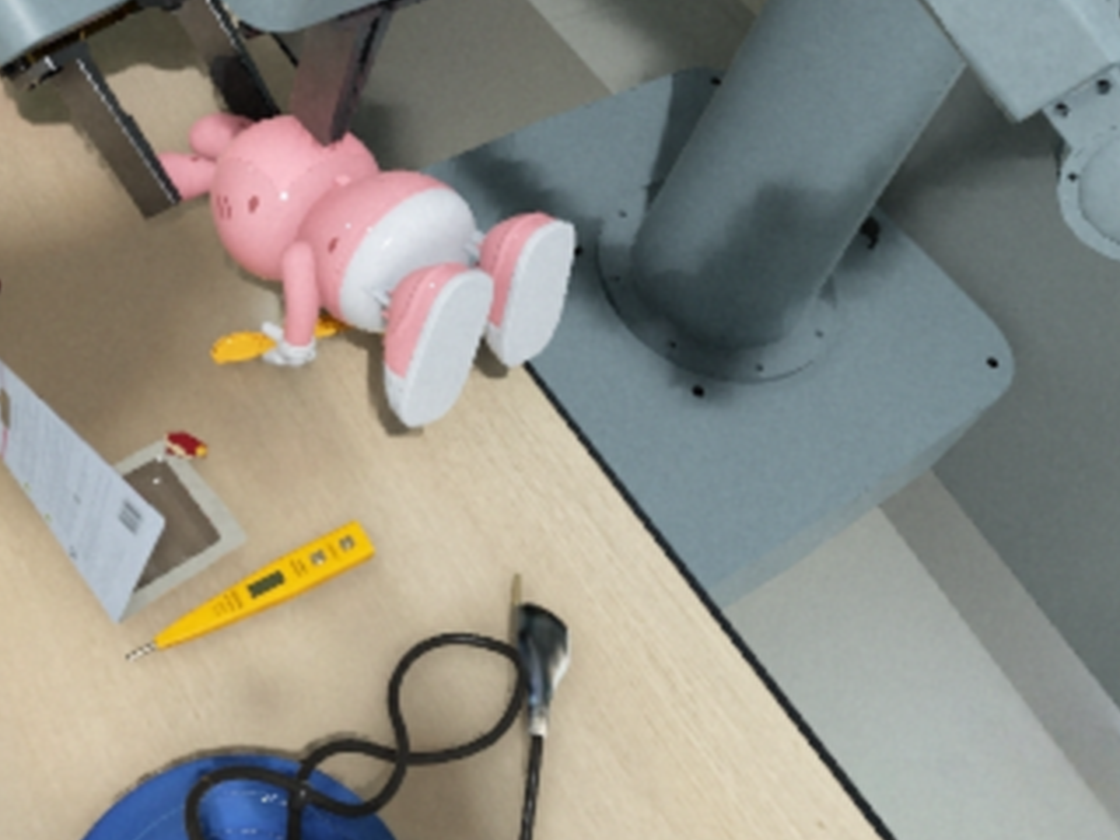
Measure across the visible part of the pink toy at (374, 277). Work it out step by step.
Real span ≈ 17.6 cm
Edges: (217, 225), (549, 336)
Apparent span = √((549 − 217)² + (336 − 225)²) = 350 px
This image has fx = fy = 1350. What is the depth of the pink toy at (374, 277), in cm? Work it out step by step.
Distance = focal length × real span / apparent span = 1350 × 17.6 / 350 = 67.9 cm
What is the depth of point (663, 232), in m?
1.269
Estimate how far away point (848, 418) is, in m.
1.285
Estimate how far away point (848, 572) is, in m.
1.596
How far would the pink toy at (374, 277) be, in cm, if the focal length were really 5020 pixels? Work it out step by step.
Distance = focal length × real span / apparent span = 5020 × 17.6 / 350 = 252.4 cm
